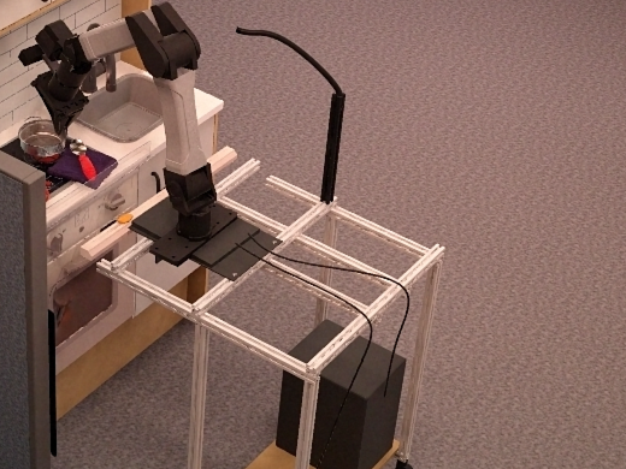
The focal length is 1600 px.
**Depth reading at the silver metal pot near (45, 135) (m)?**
3.28 m

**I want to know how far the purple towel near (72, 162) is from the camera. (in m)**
3.25 m

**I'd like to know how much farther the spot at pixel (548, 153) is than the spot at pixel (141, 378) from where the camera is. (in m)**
0.90 m

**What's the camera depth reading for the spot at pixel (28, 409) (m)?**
3.09 m

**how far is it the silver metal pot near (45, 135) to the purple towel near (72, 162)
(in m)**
0.09 m

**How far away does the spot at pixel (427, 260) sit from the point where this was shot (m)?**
3.12 m

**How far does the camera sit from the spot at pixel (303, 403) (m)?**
2.90 m

